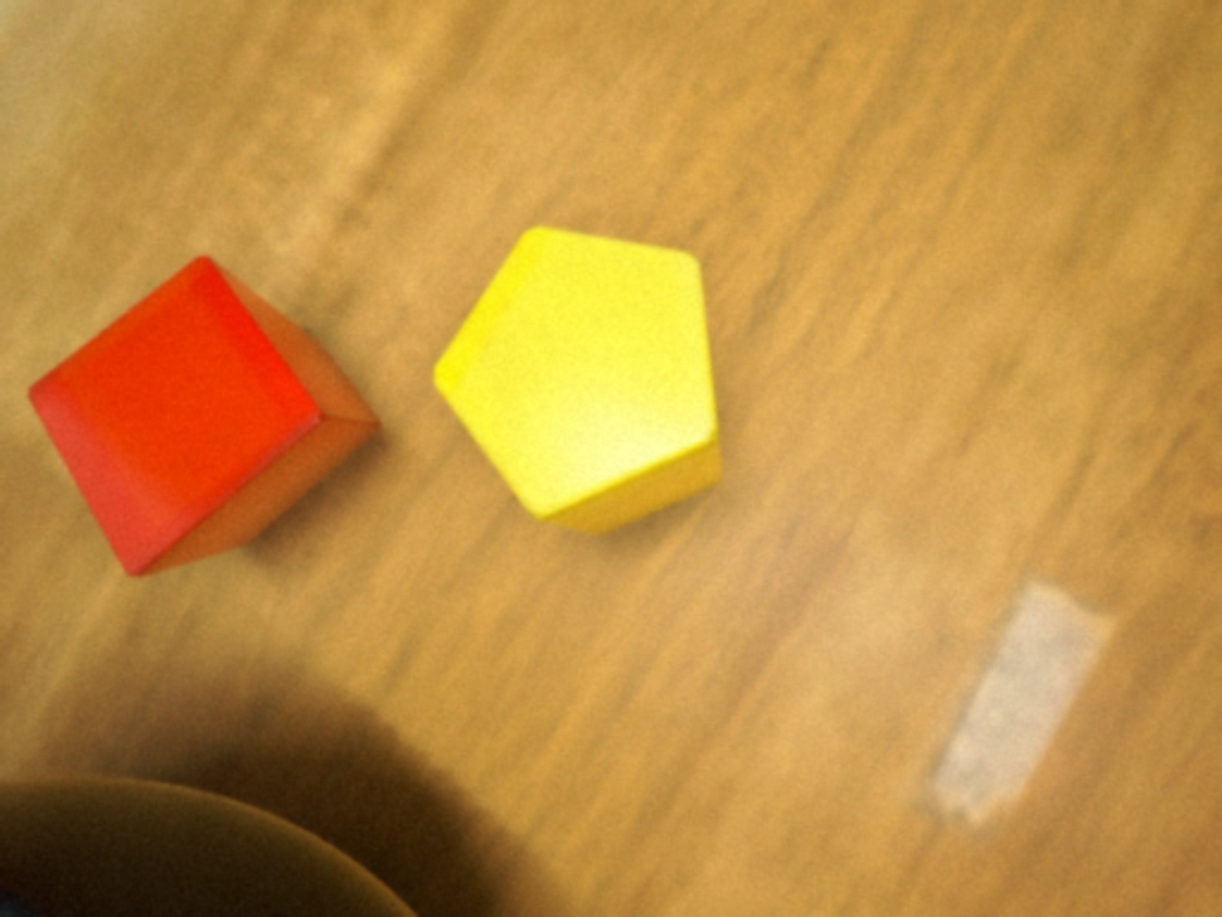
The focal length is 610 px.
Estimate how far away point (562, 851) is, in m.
0.109
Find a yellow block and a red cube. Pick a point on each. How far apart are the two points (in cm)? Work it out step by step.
Yellow block: at (595, 345), depth ~ 8.0 cm
Red cube: at (270, 414), depth ~ 9.8 cm
Gap across the image ~ 5.4 cm
Depth gap = 9.8 - 8.0 = 1.8 cm
Total distance = sqrt(gap across the image**2 + depth gap**2) = sqrt(5.4**2 + 1.8**2) = 5.7 cm
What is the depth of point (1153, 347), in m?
0.106
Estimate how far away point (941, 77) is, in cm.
12.0
